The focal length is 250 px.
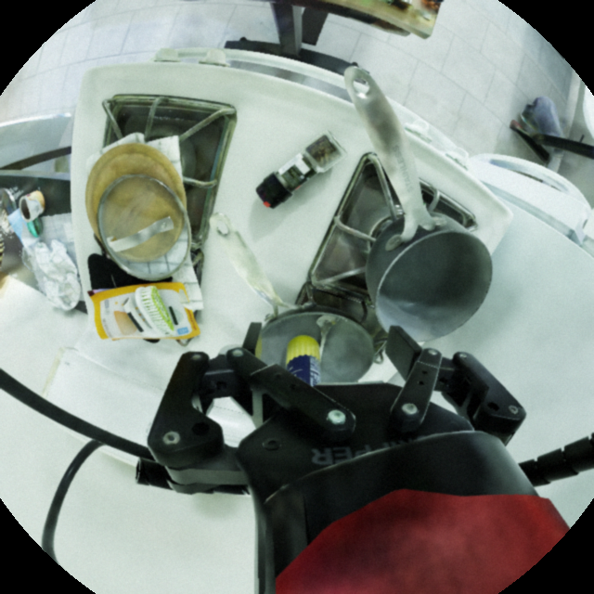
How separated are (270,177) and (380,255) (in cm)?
16.0

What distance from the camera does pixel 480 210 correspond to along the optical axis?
309mm

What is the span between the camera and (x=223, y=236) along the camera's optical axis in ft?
0.767

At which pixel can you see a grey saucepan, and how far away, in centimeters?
(422, 278), 34.5 centimeters

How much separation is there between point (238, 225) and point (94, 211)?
236mm

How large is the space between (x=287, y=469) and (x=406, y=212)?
0.704ft

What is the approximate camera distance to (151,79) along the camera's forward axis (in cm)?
20.2

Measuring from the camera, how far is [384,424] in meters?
0.073

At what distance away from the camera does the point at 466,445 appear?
33mm

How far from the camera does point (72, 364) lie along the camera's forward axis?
1.129ft

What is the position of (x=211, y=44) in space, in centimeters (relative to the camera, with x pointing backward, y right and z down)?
(-67.4, -40.6, -119.6)

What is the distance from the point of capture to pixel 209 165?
1.008 ft

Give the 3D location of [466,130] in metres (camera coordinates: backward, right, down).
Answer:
(-0.877, 0.896, -0.881)

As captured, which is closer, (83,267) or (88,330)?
(83,267)

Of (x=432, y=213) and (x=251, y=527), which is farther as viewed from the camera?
(x=251, y=527)

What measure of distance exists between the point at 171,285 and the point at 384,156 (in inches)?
13.18

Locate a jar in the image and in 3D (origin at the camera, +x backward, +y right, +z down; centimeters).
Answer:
(318, 151), at (-24.7, 2.5, -16.5)

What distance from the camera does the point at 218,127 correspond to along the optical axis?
0.897 feet

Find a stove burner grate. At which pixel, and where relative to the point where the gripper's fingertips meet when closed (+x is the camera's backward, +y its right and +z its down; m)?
(109, 118), offset (-0.033, -0.274, -0.267)
